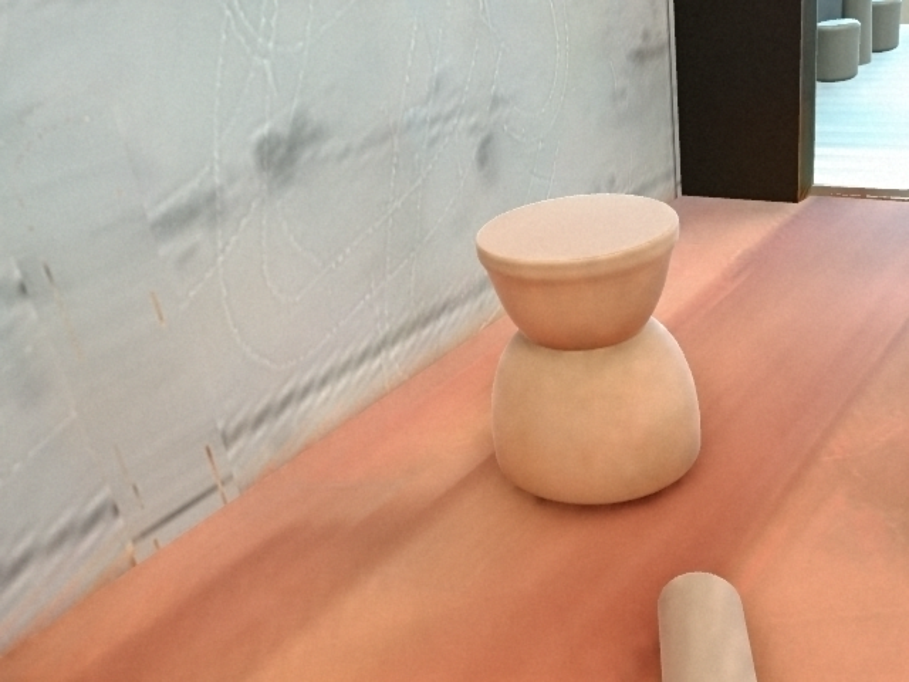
depth reading for the beige container: 17.2 cm
the beige container width: 3.7 cm
the beige container length estimate: 6.6 cm
